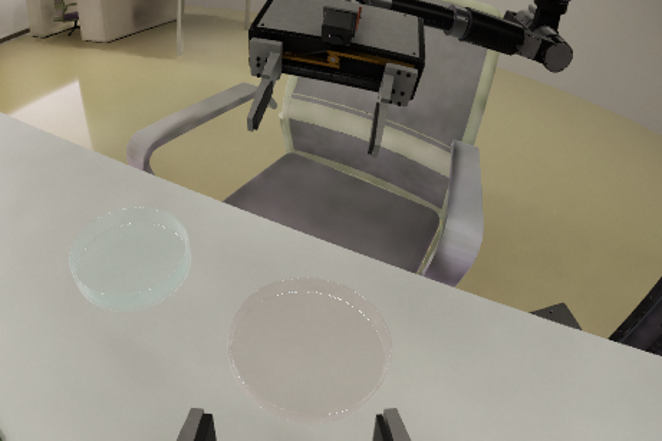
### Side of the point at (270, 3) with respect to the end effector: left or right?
Left

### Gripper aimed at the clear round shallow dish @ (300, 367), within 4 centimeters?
No

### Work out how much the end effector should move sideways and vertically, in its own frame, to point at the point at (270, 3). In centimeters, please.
2.3 centimeters left / 21.7 centimeters up

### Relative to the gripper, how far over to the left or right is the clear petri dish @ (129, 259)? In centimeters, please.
13.3 centimeters left

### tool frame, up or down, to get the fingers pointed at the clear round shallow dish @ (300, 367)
Down

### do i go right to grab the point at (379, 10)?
Yes

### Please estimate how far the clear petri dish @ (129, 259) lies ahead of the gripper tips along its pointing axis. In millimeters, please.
185 millimeters

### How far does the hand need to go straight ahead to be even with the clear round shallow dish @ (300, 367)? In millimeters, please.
118 millimeters

